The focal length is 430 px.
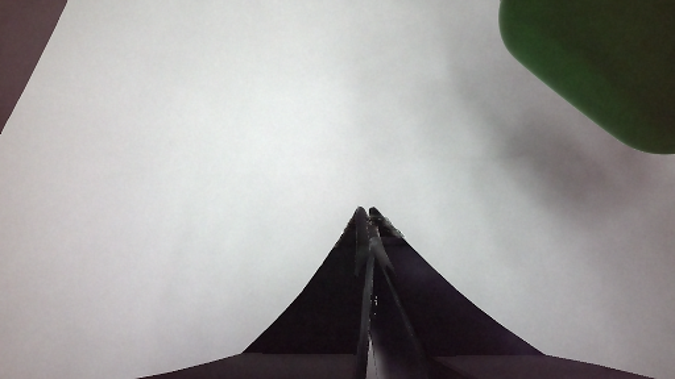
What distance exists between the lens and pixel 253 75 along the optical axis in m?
0.22

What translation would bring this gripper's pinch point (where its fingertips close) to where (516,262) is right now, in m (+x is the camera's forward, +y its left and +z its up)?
(0.045, -0.059, -0.019)

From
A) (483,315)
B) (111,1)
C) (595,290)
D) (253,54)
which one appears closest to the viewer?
(483,315)

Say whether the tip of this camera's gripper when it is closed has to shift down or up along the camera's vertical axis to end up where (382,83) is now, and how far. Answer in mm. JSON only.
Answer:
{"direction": "up", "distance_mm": 63}

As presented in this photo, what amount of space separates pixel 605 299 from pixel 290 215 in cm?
12.1

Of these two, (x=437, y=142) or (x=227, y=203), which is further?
(x=437, y=142)

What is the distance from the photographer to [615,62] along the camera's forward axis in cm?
12.6

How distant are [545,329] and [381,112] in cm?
11.5

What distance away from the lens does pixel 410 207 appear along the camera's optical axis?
0.18m

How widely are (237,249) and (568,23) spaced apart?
0.14 m

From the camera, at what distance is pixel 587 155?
195 mm

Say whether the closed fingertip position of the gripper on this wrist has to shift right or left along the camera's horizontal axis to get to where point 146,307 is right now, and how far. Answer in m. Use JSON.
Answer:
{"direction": "left", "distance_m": 0.075}

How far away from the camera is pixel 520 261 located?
0.540ft

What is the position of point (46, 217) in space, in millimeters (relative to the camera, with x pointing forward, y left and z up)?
(170, 114, -11)

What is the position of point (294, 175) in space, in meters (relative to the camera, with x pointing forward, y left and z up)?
(0.185, 0.018, 0.006)

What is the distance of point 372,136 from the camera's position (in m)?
0.20

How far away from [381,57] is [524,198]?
0.10 meters

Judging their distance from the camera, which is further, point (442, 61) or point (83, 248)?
point (442, 61)

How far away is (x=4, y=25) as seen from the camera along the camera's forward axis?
639mm

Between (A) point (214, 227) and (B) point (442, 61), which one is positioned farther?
(B) point (442, 61)

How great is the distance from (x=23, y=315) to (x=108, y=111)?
0.318 ft

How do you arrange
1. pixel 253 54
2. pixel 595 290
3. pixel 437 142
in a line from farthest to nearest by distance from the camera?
pixel 253 54 → pixel 437 142 → pixel 595 290

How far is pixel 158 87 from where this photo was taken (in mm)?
213

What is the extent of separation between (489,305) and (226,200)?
10.9cm

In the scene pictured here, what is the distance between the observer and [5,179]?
18.0 cm

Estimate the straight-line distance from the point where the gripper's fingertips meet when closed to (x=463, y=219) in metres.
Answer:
0.07

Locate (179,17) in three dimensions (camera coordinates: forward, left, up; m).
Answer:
(0.245, 0.089, 0.097)
